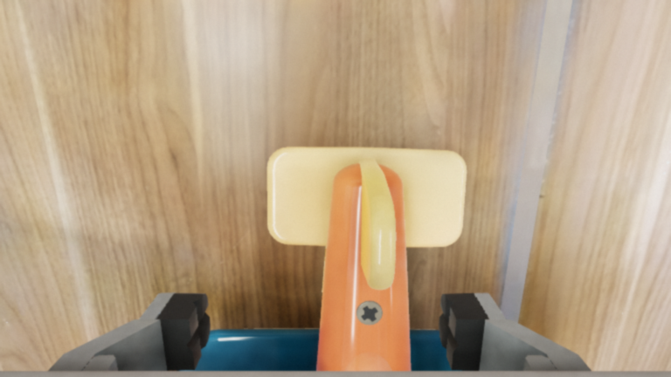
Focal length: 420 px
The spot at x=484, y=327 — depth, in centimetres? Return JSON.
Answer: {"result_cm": 12.1}
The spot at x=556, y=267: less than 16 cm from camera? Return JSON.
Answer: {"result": false}
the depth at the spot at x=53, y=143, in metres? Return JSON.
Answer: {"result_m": 0.302}
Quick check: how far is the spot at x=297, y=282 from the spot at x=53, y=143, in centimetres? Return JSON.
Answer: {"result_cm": 20.6}
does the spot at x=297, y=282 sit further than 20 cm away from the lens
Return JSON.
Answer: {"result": true}
